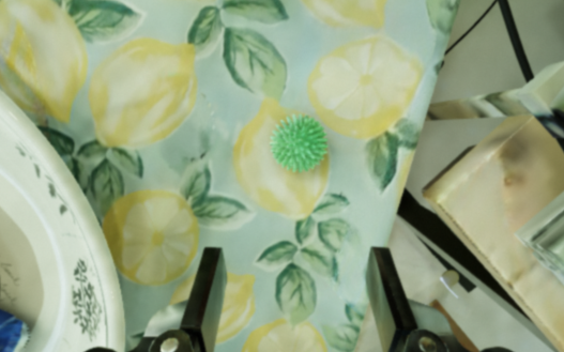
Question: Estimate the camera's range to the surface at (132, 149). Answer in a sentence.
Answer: It's roughly 0.238 m from the lens.

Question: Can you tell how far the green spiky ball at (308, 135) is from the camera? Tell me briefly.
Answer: Maybe 0.199 m.

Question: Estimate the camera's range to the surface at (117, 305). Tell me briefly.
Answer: Roughly 0.180 m.

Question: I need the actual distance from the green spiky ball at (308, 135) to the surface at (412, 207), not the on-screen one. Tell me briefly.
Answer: 0.694 m or so.

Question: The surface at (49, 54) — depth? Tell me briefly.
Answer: Approximately 0.229 m.

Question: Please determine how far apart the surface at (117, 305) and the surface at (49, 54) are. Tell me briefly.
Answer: Somewhere around 0.179 m.

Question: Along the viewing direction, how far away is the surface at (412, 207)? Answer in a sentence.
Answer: That's 0.805 m.

